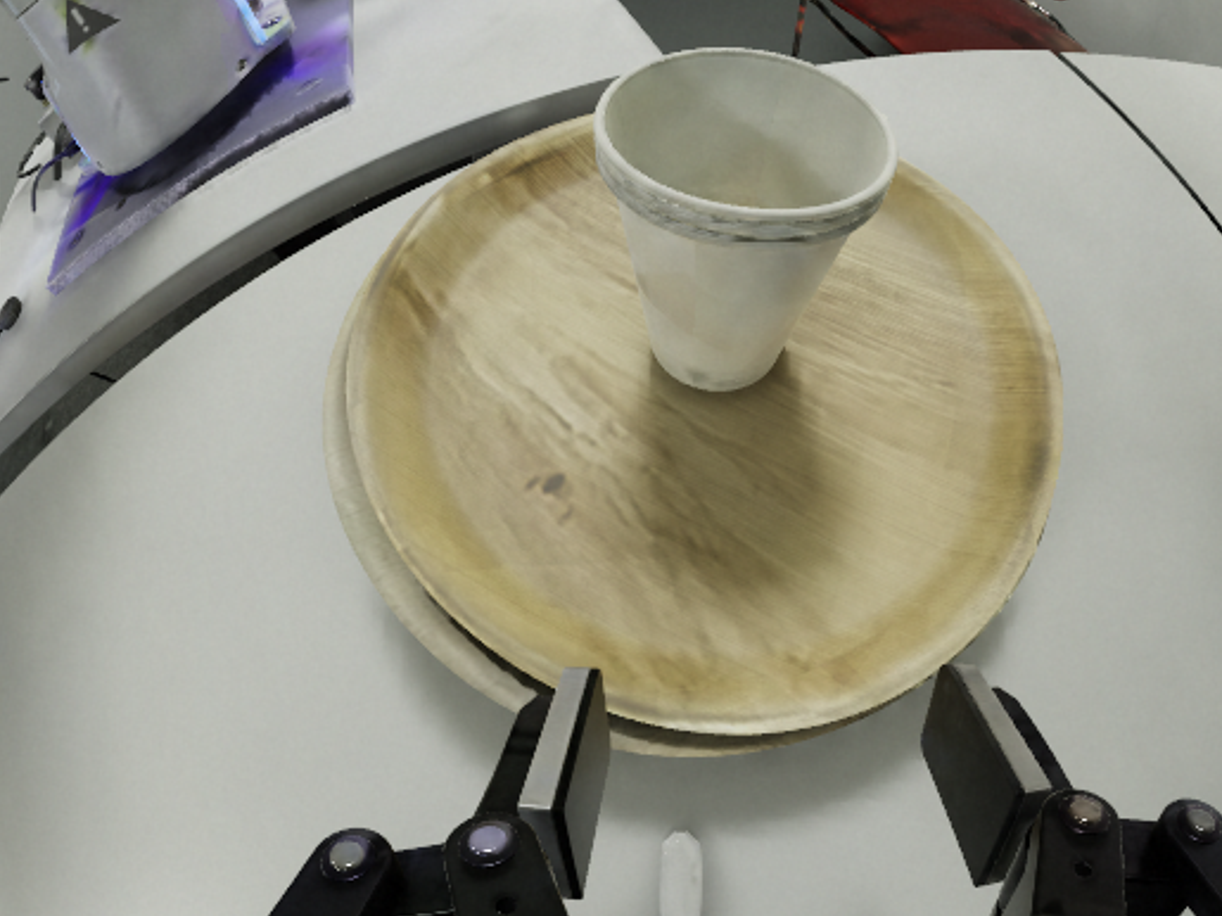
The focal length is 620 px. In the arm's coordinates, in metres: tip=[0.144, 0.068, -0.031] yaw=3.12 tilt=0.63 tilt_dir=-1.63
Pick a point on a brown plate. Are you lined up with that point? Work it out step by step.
Brown plate: at (442, 641)
Where the gripper would land if lowered vertically: (743, 689)
Gap right in the image: about -0.085 m
Gap up in the image: about 0.011 m
Image right, in the arm's axes = (cos(yaw), sin(yaw)) = (cos(3.12), sin(3.12)) = (-1.000, 0.022)
Image up, in the arm's axes = (-sin(yaw), cos(yaw)) = (-0.022, -1.000)
Move = gap right * image right + gap up * image up = -0.085 * (-1.000, 0.022) + 0.011 * (-0.022, -1.000) = (0.085, -0.013) m
Goal = tip + move = (0.144, 0.068) + (0.085, -0.013) = (0.229, 0.055) m
Distance to move = sqrt(0.085^2 + (-0.013)^2) = 0.086 m
Lined up (within 0.02 m)? 0.086 >= 0.02, so no
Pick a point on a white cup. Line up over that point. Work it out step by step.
White cup: at (705, 221)
Where the gripper would land if lowered vertically: (743, 689)
Gap right in the image: about -0.013 m
Gap up in the image: about 0.092 m
Image right, in the arm's axes = (cos(yaw), sin(yaw)) = (cos(3.12), sin(3.12)) = (-1.000, 0.022)
Image up, in the arm's axes = (-sin(yaw), cos(yaw)) = (-0.022, -1.000)
Move = gap right * image right + gap up * image up = -0.013 * (-1.000, 0.022) + 0.092 * (-0.022, -1.000) = (0.011, -0.092) m
Goal = tip + move = (0.144, 0.068) + (0.011, -0.092) = (0.155, -0.024) m
Distance to move = sqrt(0.011^2 + (-0.092)^2) = 0.093 m
Lined up before moving (within 0.02 m)? 0.093 >= 0.02, so no
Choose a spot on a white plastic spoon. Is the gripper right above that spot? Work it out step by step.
White plastic spoon: at (682, 895)
Where the gripper would land if lowered vertically: (743, 689)
Gap right in the image: about -0.017 m
Gap up in the image: about -0.072 m
Image right, in the arm's axes = (cos(yaw), sin(yaw)) = (cos(3.12), sin(3.12)) = (-1.000, 0.022)
Image up, in the arm's axes = (-sin(yaw), cos(yaw)) = (-0.022, -1.000)
Move = gap right * image right + gap up * image up = -0.017 * (-1.000, 0.022) + (-0.072) * (-0.022, -1.000) = (0.019, 0.072) m
Goal = tip + move = (0.144, 0.068) + (0.019, 0.072) = (0.163, 0.140) m
Distance to move = sqrt(0.019^2 + 0.072^2) = 0.074 m
Lined up (within 0.02 m)? 0.074 >= 0.02, so no
